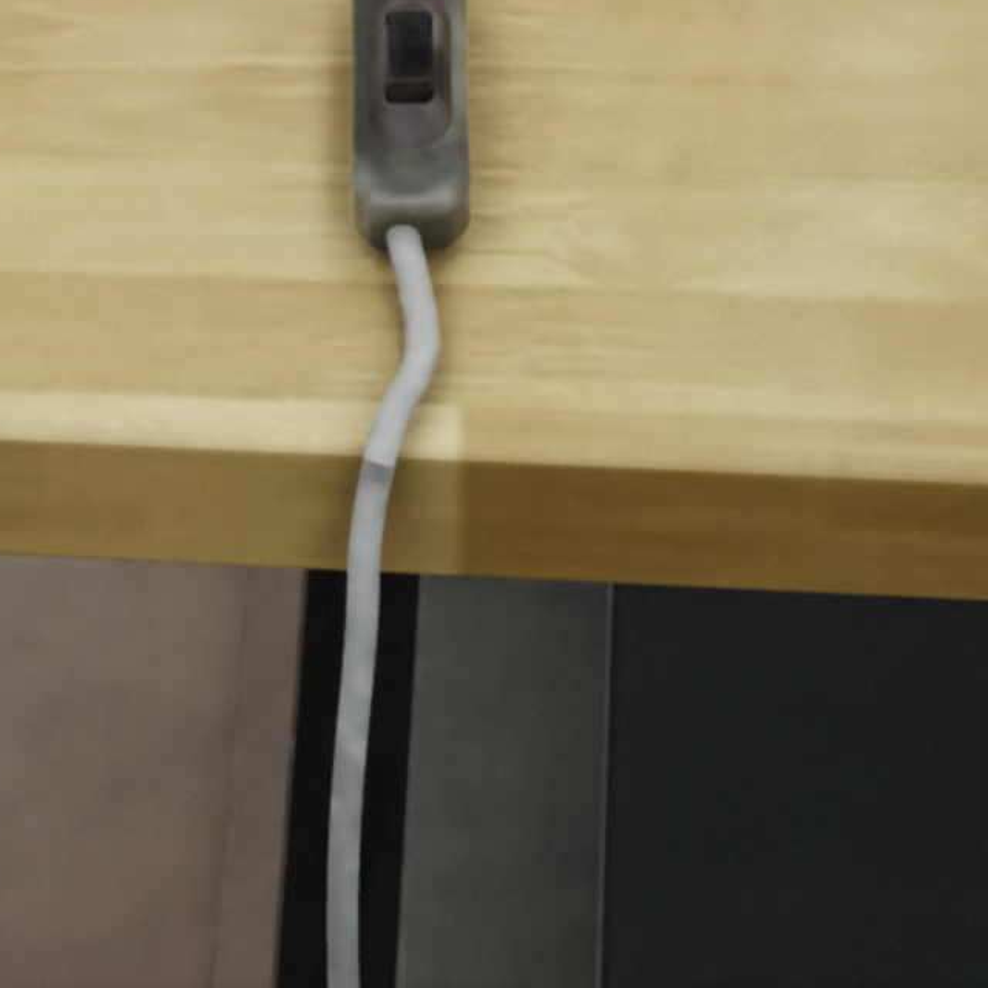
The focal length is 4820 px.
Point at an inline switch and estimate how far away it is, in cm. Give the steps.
Position in the image: (417, 184)
Endpoints: (351, 101), (467, 101)
Size in pixels = 467 − 351 = 116 px
Real size ≈ 2.1 cm
Depth = focal length × real size / size in pixels = 4820 × 2.1 / 116 = 87.3 cm
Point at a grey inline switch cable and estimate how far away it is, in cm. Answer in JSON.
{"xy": [403, 257], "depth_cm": 86.6}
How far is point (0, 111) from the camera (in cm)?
90.3
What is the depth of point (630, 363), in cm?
86.1
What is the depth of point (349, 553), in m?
0.852
